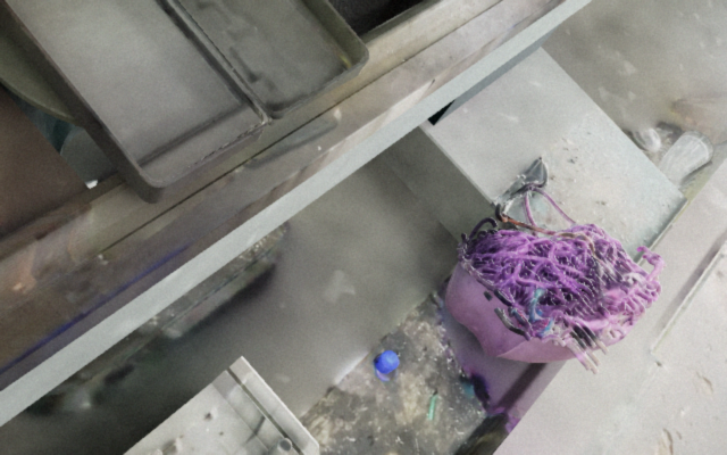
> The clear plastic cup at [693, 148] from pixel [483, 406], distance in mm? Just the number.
717
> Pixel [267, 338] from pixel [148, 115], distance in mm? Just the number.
535
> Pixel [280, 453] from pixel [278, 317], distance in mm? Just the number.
335
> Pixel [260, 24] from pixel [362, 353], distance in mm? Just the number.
568
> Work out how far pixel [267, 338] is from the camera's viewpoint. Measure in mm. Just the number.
1018
